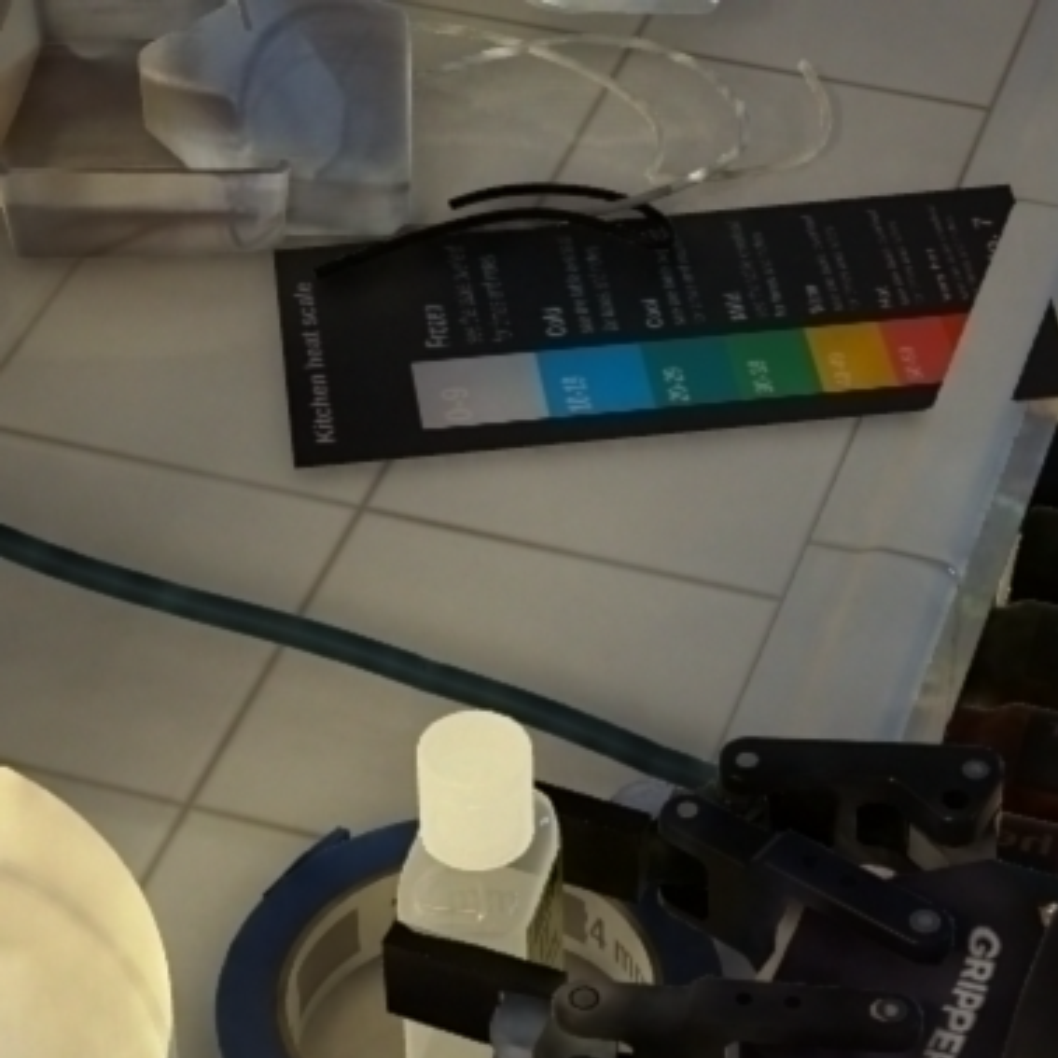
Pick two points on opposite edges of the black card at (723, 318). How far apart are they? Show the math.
Real span: about 18.9 cm
Endpoints: (282, 359), (976, 296)
Span in the image = sqrt((976 - 282)^2 + (359 - 296)^2) = 697 px
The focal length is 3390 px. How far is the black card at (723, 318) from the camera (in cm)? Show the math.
Depth = focal length * real span / span in the image = 3390 * 18.9 / 697 = 91.9 cm
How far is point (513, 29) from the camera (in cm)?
102.2
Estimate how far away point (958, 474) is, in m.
0.872
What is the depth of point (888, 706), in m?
0.809
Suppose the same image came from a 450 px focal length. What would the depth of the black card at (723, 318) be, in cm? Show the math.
Depth = focal length * real span / span in the image = 450 * 18.9 / 697 = 12.2 cm
